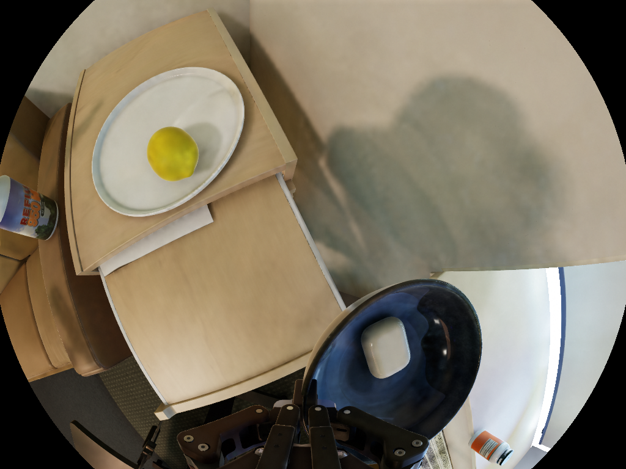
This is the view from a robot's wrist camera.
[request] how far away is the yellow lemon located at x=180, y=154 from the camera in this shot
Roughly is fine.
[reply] About 0.20 m.
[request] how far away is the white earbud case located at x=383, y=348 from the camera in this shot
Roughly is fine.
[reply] About 0.17 m.
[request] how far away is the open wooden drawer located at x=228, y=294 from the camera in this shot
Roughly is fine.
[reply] About 0.28 m.
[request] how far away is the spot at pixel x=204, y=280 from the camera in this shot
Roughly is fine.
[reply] About 0.28 m.
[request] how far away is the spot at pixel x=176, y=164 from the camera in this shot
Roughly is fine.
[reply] About 0.20 m.
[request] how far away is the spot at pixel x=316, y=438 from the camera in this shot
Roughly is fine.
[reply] About 0.08 m.
